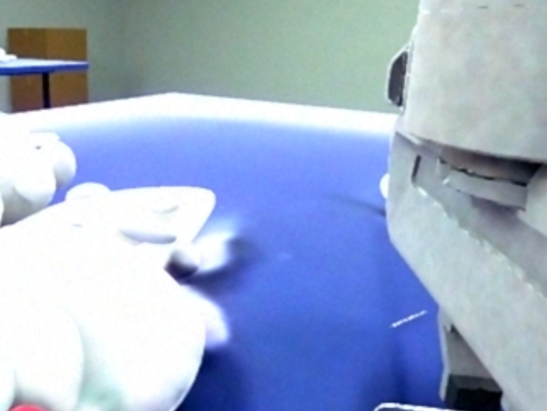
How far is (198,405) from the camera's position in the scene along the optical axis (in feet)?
0.755

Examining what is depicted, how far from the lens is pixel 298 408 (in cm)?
24.0

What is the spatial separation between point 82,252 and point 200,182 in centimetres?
35.0

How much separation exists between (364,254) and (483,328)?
0.227 meters

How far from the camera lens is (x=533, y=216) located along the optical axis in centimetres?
16.9

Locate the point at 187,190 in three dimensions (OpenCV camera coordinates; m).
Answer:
(-0.066, -0.011, 0.371)

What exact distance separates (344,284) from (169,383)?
0.180m

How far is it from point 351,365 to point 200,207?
150mm

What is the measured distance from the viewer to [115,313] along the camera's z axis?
21.2 centimetres

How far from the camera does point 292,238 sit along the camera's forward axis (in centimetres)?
43.8

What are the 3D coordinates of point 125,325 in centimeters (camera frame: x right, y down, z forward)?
(-6.4, 5.1, 21.1)

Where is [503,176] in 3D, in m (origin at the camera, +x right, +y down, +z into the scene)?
(0.064, -0.009, 0.175)

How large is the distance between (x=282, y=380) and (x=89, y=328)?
3.94 inches

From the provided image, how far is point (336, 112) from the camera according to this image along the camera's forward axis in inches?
46.98

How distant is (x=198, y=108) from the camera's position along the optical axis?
1.140 metres

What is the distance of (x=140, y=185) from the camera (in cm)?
54.0

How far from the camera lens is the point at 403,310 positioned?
1.126 ft
